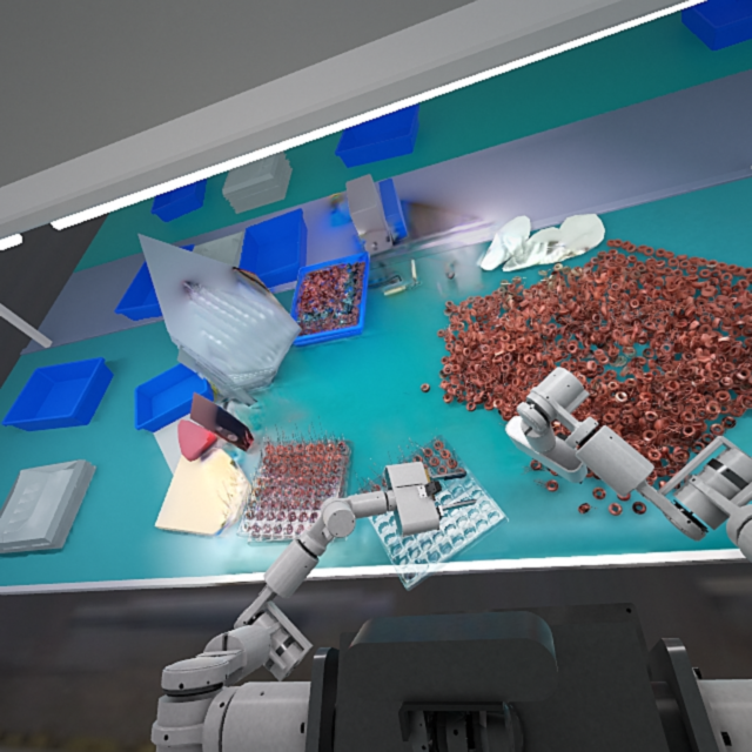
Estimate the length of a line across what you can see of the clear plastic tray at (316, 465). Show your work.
Actual span ≈ 28.1 cm
Edges: (282, 540), (309, 440)
Span in the image = √((309 - 282)² + (540 - 440)²) = 104 px
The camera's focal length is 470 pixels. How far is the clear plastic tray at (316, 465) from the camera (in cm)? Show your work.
Depth = focal length · actual span / span in the image = 470 · 28.1 / 104 = 127.0 cm
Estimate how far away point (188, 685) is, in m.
0.597
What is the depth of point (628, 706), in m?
0.415
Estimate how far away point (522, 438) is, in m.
0.953
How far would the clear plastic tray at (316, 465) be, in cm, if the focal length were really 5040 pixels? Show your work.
Depth = focal length · actual span / span in the image = 5040 · 28.1 / 104 = 1361.8 cm
